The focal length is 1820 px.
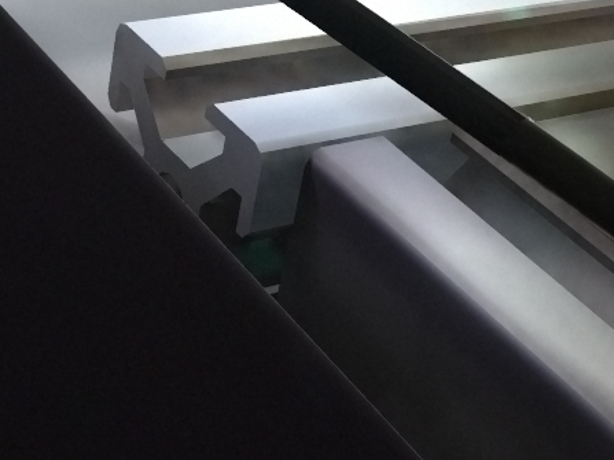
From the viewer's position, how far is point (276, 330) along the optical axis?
0.136 meters

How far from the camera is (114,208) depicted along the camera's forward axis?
5.77 inches

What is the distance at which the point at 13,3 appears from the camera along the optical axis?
31.0 centimetres

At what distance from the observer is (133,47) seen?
9.87 inches

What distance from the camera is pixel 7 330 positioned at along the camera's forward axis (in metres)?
0.130

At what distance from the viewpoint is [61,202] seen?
0.146 meters

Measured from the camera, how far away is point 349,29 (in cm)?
22.3

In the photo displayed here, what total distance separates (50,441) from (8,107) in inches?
1.76

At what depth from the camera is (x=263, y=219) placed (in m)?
0.234

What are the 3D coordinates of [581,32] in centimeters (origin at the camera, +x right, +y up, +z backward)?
(4.5, 3.2, -29.4)

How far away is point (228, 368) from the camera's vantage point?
13.1 centimetres

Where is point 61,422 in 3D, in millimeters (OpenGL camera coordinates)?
(-16, -13, -123)

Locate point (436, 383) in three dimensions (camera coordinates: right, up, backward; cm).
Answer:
(1.5, -1.8, -21.9)
